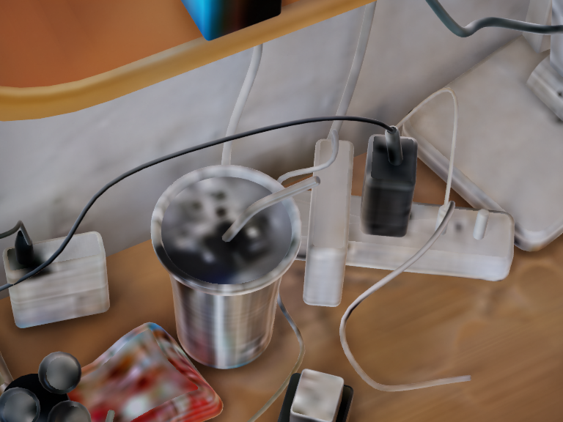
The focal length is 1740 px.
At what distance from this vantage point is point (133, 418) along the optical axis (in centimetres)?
104.9

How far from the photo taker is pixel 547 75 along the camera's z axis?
1.205 metres

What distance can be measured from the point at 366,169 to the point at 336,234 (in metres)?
0.057

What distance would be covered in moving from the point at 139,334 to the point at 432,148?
0.808 ft

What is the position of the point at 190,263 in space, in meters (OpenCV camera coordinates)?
(-0.053, 0.031, 1.017)

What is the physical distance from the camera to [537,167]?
1181 mm

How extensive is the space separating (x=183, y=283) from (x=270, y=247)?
57 mm

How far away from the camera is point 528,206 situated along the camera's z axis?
3.814 feet

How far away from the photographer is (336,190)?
1.077 meters

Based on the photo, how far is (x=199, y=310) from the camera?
1.046 m

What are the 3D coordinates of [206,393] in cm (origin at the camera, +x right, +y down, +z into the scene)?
(-4.6, 11.1, 106.1)

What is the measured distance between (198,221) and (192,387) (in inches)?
4.16

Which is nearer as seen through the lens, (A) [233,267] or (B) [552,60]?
(A) [233,267]

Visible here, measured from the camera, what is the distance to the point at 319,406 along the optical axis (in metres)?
1.037

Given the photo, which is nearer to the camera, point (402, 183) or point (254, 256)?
point (254, 256)

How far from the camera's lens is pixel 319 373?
41.32 inches

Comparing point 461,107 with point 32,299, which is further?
point 461,107
